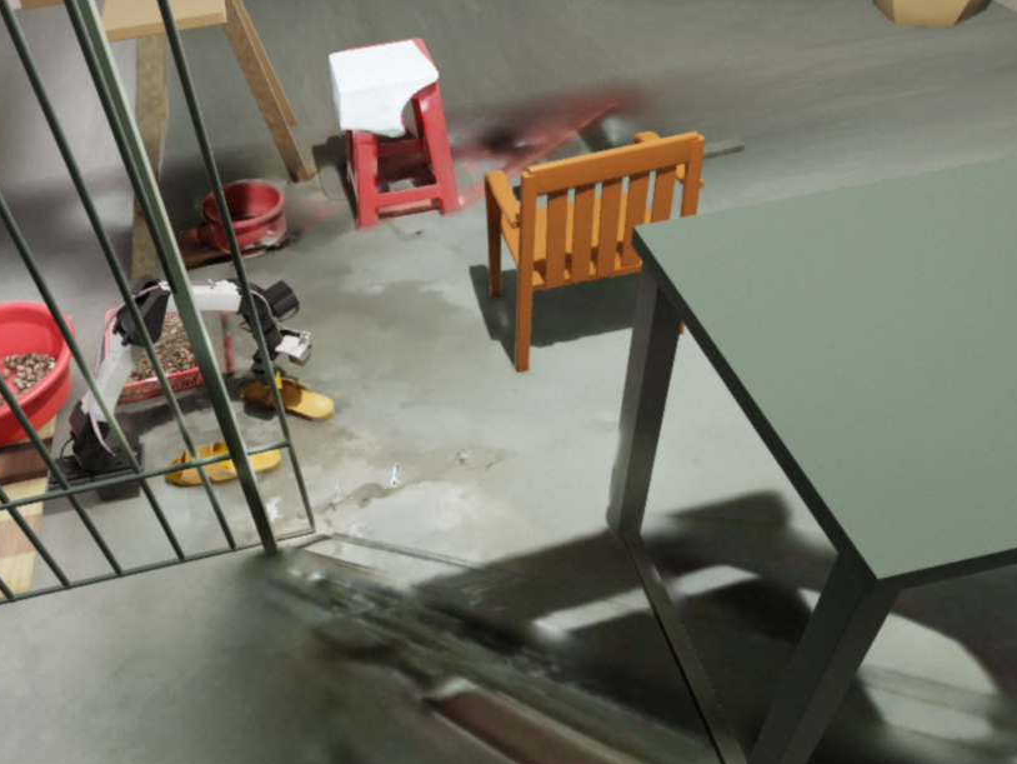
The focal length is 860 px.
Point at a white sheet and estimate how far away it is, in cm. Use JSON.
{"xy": [392, 79], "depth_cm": 242.4}
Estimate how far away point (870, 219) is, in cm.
127.7
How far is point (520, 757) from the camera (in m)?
1.496
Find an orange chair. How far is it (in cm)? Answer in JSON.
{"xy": [584, 231], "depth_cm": 195.9}
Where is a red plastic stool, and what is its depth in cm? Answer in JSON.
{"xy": [434, 121], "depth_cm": 255.1}
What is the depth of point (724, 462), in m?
1.922
